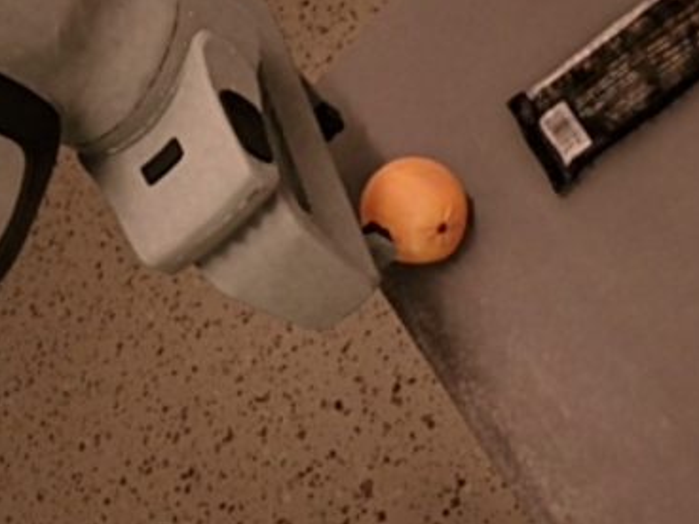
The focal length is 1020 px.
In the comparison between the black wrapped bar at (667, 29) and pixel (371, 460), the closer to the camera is the black wrapped bar at (667, 29).
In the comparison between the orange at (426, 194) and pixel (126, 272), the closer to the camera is the orange at (426, 194).
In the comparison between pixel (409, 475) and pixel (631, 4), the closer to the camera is pixel (631, 4).
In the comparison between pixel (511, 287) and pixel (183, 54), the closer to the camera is pixel (183, 54).
